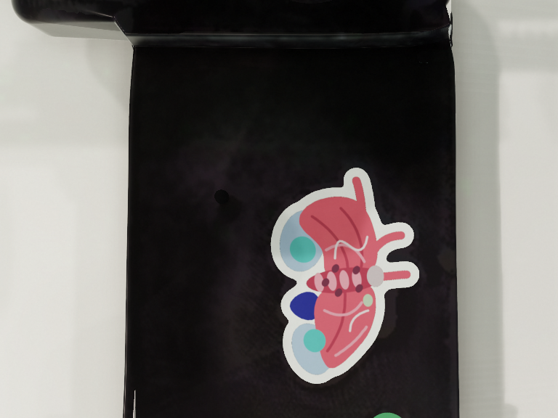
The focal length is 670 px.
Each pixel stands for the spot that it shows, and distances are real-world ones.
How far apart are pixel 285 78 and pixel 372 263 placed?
0.165 feet

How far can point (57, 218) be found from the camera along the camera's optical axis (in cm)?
19.8

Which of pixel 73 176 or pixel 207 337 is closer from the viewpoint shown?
pixel 207 337

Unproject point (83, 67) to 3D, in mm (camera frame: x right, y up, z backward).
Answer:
(-59, 42, -201)

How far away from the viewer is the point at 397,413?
6.25 inches

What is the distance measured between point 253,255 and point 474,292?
6.6 centimetres

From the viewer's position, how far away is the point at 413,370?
159 millimetres

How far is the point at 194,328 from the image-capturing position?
0.162 meters

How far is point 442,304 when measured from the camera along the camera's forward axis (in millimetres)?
160

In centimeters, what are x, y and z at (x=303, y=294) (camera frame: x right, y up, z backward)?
(0.6, -2.1, -16.2)

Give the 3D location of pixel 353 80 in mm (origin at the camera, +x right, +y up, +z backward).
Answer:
(18, 32, -166)

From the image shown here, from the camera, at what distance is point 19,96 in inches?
7.94

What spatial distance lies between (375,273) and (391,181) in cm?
2.3

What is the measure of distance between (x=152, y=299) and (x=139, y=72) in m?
0.057

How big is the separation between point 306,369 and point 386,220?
0.133ft

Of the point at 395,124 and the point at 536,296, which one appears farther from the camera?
the point at 536,296

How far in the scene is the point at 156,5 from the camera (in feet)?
0.519

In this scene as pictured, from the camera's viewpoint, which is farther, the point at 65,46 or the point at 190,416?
the point at 65,46

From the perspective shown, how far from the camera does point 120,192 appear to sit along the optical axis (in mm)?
197

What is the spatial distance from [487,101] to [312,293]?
0.257 feet

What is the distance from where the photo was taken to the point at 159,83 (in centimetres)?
16.8
